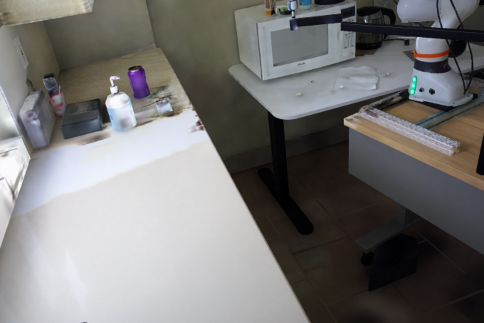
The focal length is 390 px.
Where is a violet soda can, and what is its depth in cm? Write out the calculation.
Pixel: (139, 76)
Endpoints: (134, 66), (142, 98)
Size in the image = sqrt((142 - 134)^2 + (98 - 66)^2) = 33 px
True size: about 12.6 cm
Distance = focal length * true size / size in the image = 390 * 12.6 / 33 = 148.9 cm
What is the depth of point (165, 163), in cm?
105.9
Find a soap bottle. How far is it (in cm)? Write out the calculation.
Pixel: (122, 119)
Endpoints: (110, 77), (126, 130)
Size in the image = sqrt((126 - 110)^2 + (130 - 77)^2) = 55 px
True size: about 17.9 cm
Distance = focal length * true size / size in the image = 390 * 17.9 / 55 = 126.9 cm
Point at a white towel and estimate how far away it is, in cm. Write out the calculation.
Pixel: (369, 80)
Endpoints: (337, 78), (377, 78)
Size in the image = 377 - 337 = 40 px
True size: about 18.0 cm
Distance = focal length * true size / size in the image = 390 * 18.0 / 40 = 175.5 cm
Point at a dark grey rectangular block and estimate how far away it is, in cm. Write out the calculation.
Pixel: (92, 118)
Endpoints: (61, 122), (103, 114)
Size in the image = sqrt((103 - 61)^2 + (122 - 114)^2) = 43 px
True size: about 14.5 cm
Distance = focal length * true size / size in the image = 390 * 14.5 / 43 = 131.5 cm
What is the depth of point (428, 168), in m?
1.256
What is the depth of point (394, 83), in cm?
174.8
